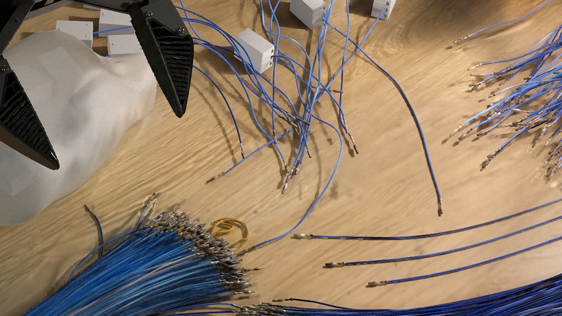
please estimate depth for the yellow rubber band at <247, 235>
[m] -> 1.18 m
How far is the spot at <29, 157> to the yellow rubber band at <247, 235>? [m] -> 0.26 m
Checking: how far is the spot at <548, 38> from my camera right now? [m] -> 1.37 m
